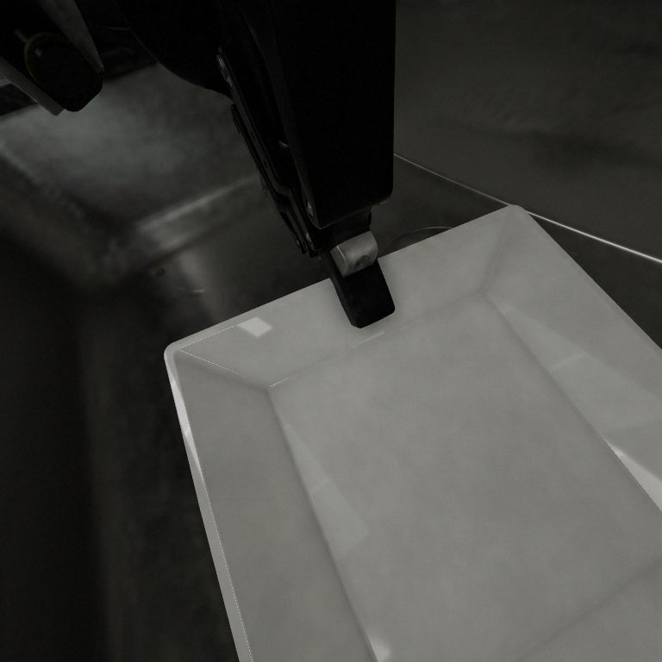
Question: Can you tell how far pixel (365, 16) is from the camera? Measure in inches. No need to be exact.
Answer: 2 inches.

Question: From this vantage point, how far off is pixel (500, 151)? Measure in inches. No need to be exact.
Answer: 8 inches.

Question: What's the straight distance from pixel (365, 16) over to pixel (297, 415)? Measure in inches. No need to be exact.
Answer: 5 inches.

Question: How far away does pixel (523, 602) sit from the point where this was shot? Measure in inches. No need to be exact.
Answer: 3 inches.

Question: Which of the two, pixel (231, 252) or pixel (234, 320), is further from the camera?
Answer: Pixel (231, 252).

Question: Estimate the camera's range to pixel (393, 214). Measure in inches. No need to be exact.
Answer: 10 inches.

